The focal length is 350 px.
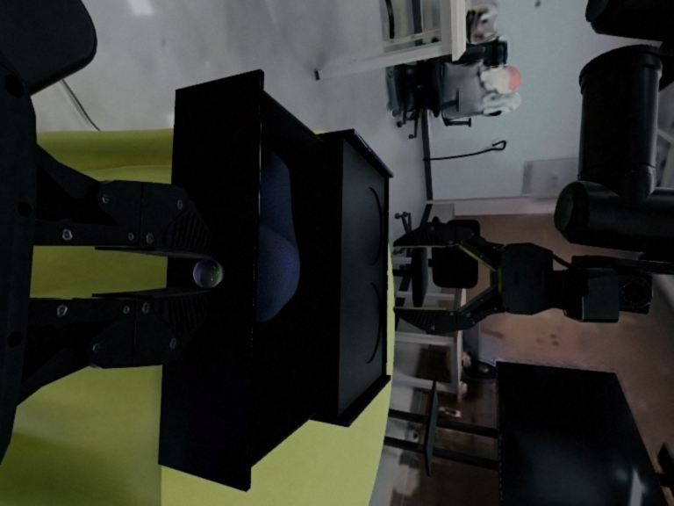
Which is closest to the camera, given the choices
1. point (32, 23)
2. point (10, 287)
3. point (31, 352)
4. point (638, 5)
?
point (10, 287)

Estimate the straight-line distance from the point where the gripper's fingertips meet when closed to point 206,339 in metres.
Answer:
0.04

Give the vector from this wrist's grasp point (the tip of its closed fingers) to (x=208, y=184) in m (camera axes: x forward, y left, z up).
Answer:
(0.009, -0.004, 0.052)

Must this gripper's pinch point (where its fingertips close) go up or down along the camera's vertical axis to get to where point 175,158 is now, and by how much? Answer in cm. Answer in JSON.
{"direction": "up", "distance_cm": 7.1}

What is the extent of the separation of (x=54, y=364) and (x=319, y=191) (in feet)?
0.83

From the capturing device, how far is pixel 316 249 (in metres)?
0.32

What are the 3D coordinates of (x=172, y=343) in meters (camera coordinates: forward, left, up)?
(0.152, 0.071, -0.039)

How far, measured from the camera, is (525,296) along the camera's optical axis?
39.1cm

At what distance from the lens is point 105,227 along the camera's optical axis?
109mm

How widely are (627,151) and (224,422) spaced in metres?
0.48

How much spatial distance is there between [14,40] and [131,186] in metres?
0.56

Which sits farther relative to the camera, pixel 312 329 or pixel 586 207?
pixel 586 207

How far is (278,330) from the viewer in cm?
32.5

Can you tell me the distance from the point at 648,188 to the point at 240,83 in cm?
44.3

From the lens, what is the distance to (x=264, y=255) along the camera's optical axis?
212mm

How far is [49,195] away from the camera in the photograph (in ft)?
0.33

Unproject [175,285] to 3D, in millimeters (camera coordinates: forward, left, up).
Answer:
(214, 99, -20)

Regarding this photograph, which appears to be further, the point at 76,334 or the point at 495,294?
the point at 495,294

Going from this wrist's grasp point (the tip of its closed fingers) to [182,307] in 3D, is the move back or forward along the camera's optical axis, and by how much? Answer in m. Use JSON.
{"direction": "back", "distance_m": 0.041}

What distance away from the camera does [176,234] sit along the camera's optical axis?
154 millimetres

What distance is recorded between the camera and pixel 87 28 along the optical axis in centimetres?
54.8

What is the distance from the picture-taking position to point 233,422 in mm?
192

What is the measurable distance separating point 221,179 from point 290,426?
7.12 inches

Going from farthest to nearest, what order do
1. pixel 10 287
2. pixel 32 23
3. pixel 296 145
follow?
1. pixel 32 23
2. pixel 296 145
3. pixel 10 287

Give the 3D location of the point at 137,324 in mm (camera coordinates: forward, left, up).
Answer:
(127, 72, -26)

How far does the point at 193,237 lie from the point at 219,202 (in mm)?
41
